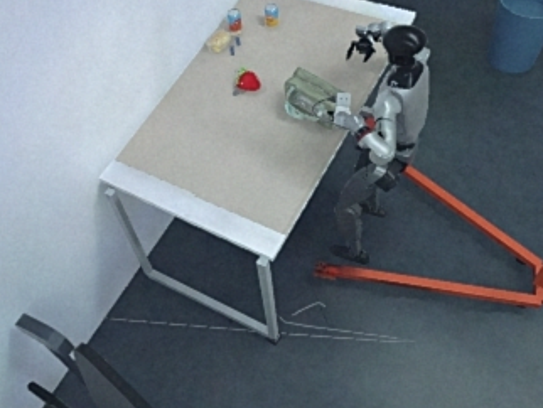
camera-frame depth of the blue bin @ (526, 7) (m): 3.37
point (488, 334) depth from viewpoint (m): 2.72
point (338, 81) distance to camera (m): 2.53
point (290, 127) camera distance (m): 2.41
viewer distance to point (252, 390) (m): 2.64
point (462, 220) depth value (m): 3.03
